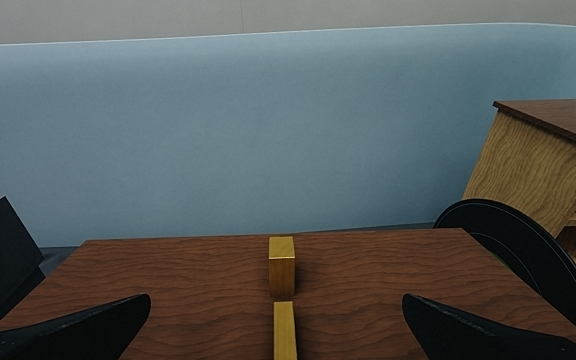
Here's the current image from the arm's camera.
What's the distance from my viewpoint to the point at [305, 157] (centimetres)? Just the number.

48.5

distance camera the point at [66, 142]
(Unit: centimetres) Just the number.

45.3

Compute the depth of the point at [261, 52] in camera coordinates. (Unit: centimetres) Just the number.

43.0

